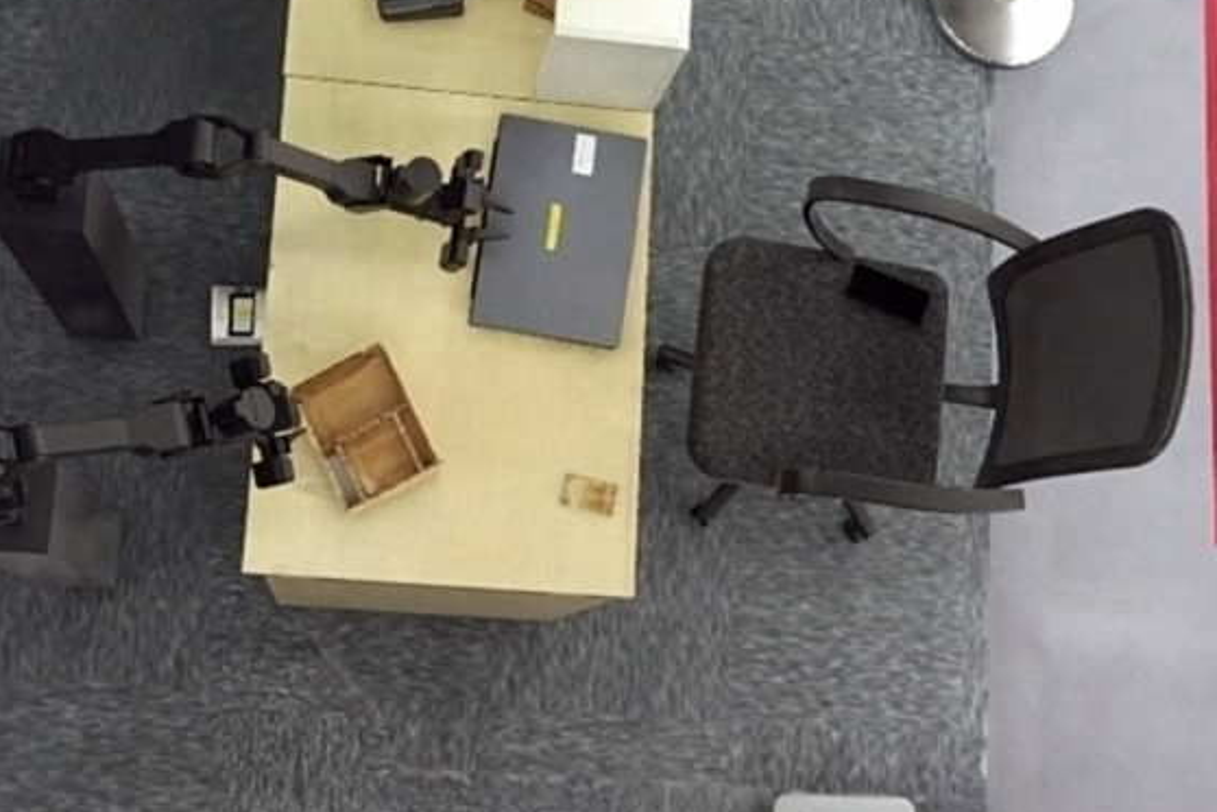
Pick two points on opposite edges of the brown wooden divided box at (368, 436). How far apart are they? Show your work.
Real span ≈ 21.5 cm
Opposite edges: (333, 365), (397, 493)
Apparent span = √((397 − 333)² + (493 − 365)²) = 143 px
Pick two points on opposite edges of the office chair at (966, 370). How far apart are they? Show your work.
Real span ≈ 83.3 cm
Opposite edges: (695, 343), (1186, 393)
Apparent span = √((1186 − 695)² + (393 − 343)²) = 494 px
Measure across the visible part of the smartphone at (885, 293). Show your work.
Real span ≈ 15.4 cm
Opposite edges: (850, 279), (926, 311)
Apparent span = √((926 − 850)² + (311 − 279)²) = 82 px
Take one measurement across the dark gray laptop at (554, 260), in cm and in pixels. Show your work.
Real span ≈ 35.9 cm
Opposite edges: (542, 338), (575, 124)
Apparent span = √((575 − 542)² + (338 − 124)²) = 217 px
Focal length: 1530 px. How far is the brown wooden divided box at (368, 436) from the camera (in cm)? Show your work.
Distance from the camera = focal length × real span ÷ apparent span = 1530 × 21.5 ÷ 143 = 230.0 cm
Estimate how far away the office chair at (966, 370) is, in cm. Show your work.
Distance from the camera = focal length × real span ÷ apparent span = 1530 × 83.3 ÷ 494 = 258.0 cm
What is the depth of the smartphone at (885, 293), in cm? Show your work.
Distance from the camera = focal length × real span ÷ apparent span = 1530 × 15.4 ÷ 82 = 287.3 cm
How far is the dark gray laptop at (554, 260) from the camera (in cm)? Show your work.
Distance from the camera = focal length × real span ÷ apparent span = 1530 × 35.9 ÷ 217 = 253.1 cm
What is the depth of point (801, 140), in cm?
335.5
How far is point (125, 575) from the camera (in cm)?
302.0
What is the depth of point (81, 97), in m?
3.163
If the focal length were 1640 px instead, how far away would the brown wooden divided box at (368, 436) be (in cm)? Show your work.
Distance from the camera = focal length × real span ÷ apparent span = 1640 × 21.5 ÷ 143 = 246.6 cm
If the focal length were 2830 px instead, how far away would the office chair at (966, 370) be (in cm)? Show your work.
Distance from the camera = focal length × real span ÷ apparent span = 2830 × 83.3 ÷ 494 = 477.2 cm
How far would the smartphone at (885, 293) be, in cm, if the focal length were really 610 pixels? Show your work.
Distance from the camera = focal length × real span ÷ apparent span = 610 × 15.4 ÷ 82 = 114.6 cm
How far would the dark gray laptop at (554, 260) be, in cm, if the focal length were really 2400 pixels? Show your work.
Distance from the camera = focal length × real span ÷ apparent span = 2400 × 35.9 ÷ 217 = 397.1 cm
